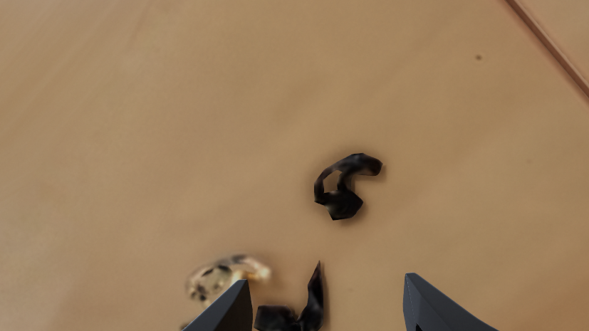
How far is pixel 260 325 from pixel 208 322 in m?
0.132

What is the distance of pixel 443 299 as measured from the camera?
0.087m

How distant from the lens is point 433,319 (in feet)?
0.272

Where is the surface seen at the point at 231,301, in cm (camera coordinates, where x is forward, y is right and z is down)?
(9.4, -1.5, 3.4)

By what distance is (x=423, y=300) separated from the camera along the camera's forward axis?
89mm

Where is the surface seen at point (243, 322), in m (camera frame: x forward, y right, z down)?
(0.102, -0.014, 0.042)

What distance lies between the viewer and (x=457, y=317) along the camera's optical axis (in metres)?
0.077

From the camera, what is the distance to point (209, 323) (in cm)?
8.2

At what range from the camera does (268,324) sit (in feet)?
0.666

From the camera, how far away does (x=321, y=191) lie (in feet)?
0.638

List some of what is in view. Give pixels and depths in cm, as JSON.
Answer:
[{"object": "curled dark scrap", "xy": [337, 208], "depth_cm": 19.4}]

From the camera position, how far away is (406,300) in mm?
108

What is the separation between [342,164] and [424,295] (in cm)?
11.0
